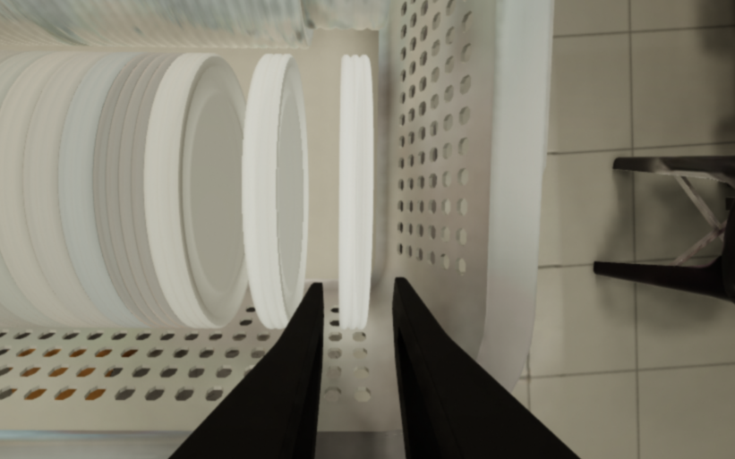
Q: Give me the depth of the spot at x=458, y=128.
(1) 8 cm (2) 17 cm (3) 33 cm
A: (2)
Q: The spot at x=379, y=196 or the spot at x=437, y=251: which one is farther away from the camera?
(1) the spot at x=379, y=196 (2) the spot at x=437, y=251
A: (1)
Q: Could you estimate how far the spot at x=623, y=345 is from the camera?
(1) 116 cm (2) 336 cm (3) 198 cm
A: (1)
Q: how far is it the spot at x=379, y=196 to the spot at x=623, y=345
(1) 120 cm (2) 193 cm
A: (1)
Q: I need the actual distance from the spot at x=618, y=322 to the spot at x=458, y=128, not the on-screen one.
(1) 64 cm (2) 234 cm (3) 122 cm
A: (3)
